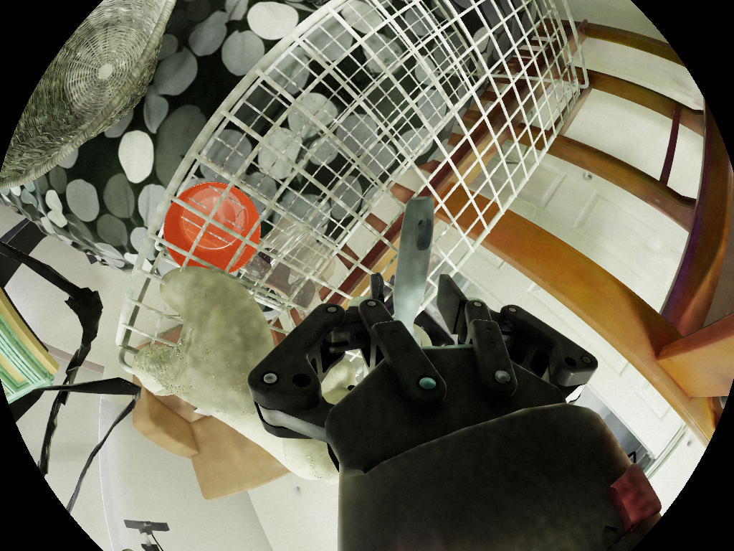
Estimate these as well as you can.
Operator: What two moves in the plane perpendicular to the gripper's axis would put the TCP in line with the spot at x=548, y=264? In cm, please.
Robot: right by 25.1 cm, down by 4.1 cm
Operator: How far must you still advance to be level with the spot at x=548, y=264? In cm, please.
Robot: about 15.2 cm
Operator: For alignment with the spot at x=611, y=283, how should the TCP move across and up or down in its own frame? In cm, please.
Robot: right by 32.4 cm, down by 3.8 cm
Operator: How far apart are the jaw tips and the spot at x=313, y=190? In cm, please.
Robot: about 36.2 cm
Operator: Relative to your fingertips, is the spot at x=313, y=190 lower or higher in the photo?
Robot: higher
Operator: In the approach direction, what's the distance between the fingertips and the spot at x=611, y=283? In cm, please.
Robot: about 7.4 cm
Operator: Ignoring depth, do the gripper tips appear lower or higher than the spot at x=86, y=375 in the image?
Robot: higher
